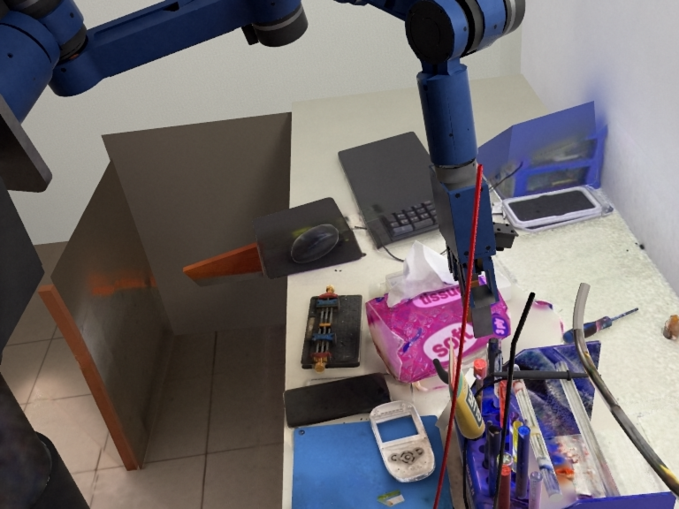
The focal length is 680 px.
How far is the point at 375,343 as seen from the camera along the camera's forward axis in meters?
1.00

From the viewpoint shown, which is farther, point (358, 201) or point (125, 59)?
point (358, 201)

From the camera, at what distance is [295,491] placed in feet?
2.88

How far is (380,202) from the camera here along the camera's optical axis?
1389 mm

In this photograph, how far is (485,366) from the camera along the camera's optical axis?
30.15 inches

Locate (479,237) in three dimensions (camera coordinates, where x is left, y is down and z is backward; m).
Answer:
(-0.141, -0.017, -0.685)

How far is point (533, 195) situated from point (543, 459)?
74.1 centimetres

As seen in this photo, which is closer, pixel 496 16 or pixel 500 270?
pixel 496 16

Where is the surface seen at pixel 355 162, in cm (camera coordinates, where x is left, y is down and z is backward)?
(-3.7, -21.0, -154.2)

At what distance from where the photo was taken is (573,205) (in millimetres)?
1293

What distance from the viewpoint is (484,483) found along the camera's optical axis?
751 millimetres

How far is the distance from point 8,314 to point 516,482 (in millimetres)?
549

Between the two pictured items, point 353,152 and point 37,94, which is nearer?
point 37,94

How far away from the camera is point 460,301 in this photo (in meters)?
1.01

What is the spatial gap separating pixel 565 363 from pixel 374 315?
0.30 m

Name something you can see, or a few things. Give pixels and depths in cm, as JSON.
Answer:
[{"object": "cable", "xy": [667, 474], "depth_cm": 48.2}, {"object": "screwdriver", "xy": [590, 331], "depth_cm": 102.9}, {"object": "black circuit board holder", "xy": [331, 338], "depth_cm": 107.0}, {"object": "tablet", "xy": [568, 204], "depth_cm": 129.8}, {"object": "black computer mouse", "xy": [317, 246], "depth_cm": 127.8}]

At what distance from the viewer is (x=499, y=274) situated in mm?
1137

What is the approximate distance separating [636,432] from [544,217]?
0.80 m
